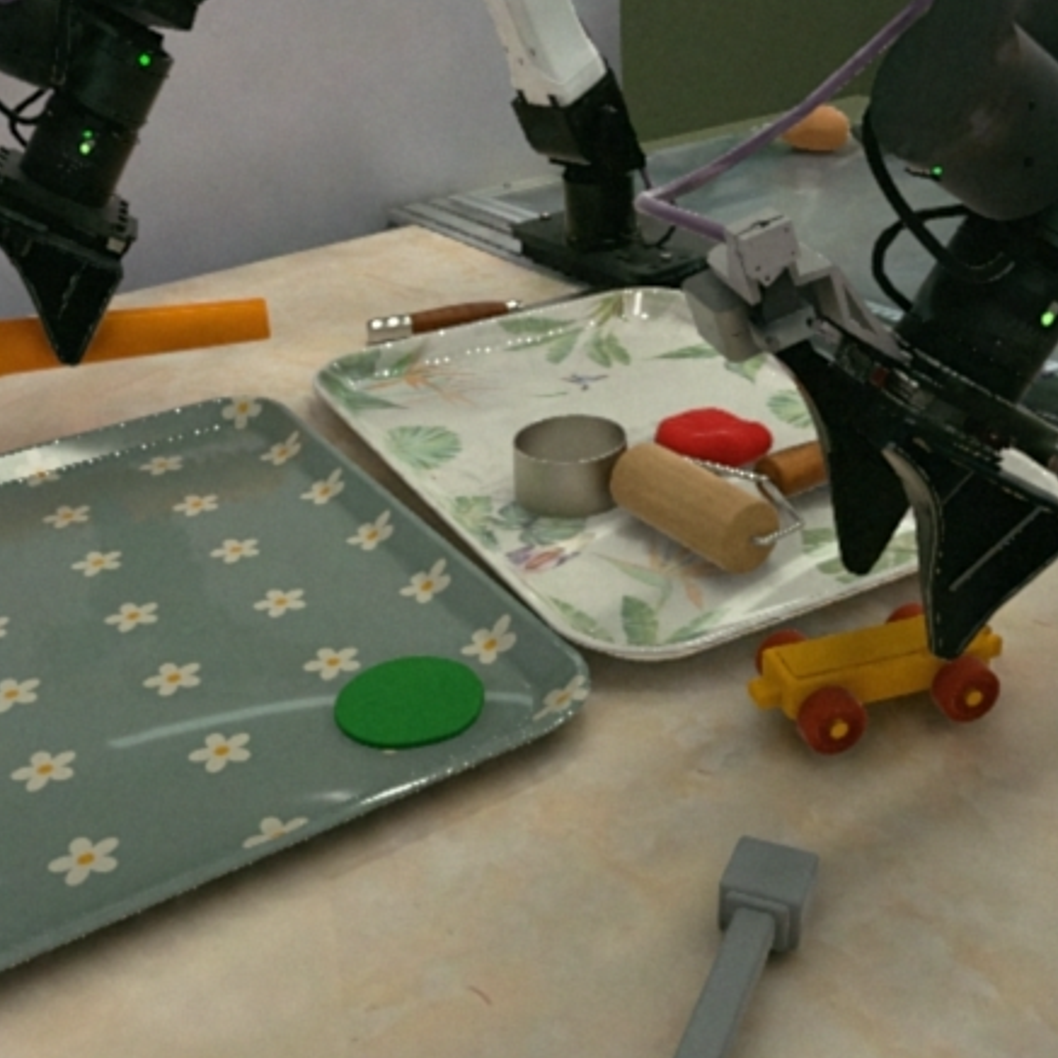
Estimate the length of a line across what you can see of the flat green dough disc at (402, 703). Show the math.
Physical size ~ 6.8 cm
Edge pixels: (334, 703), (484, 703)
Size in pixels = 484 - 334 = 150 px
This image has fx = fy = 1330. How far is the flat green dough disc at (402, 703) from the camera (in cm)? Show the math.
Depth = focal length * physical size / size in pixels = 1330 * 6.8 / 150 = 60.3 cm
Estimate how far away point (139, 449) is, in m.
0.866
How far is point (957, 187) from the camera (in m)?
0.461
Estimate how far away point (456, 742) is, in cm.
58.0
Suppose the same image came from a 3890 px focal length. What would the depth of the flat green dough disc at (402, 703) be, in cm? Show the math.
Depth = focal length * physical size / size in pixels = 3890 * 6.8 / 150 = 176.3 cm
